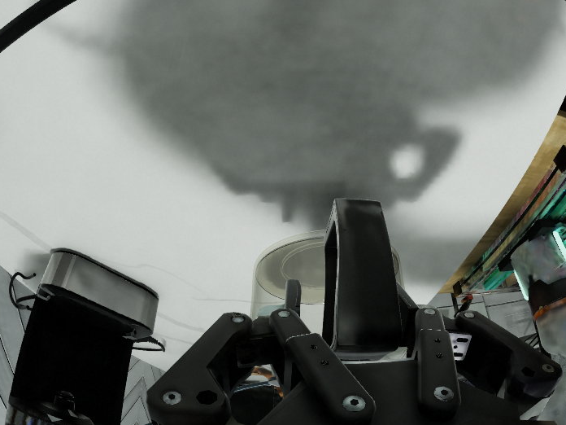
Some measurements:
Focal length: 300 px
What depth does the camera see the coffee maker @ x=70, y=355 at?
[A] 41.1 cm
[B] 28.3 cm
[B]
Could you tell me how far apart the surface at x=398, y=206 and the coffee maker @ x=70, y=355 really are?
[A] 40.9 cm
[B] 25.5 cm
[A]
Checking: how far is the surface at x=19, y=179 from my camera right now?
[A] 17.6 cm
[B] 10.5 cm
[A]
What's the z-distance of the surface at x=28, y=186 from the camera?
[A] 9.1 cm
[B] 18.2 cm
[B]
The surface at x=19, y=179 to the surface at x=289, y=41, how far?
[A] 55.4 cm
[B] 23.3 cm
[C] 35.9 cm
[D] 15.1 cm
[B]
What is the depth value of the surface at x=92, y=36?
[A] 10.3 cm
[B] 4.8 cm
[A]
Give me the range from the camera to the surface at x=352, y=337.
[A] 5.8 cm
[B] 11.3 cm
[B]
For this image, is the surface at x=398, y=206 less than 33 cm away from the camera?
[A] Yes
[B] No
[A]
